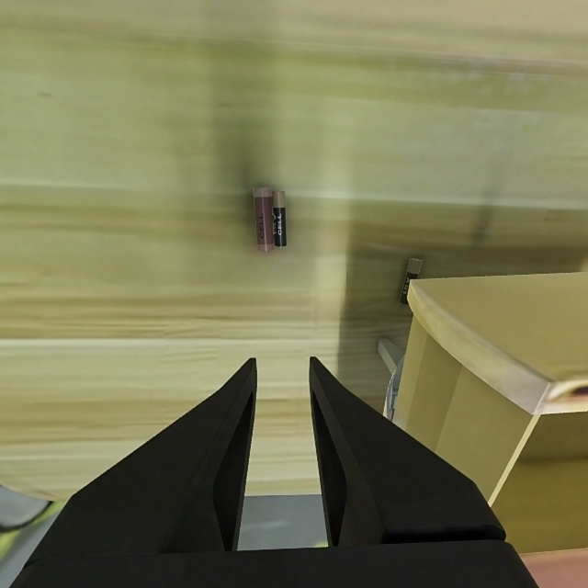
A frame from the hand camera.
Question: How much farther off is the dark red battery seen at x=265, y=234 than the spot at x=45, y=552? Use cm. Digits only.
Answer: 16.3

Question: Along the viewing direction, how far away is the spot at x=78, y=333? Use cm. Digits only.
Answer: 23.4

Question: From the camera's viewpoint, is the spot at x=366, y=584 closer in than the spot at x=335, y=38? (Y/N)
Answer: Y.

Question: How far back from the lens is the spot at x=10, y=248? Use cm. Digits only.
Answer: 20.1

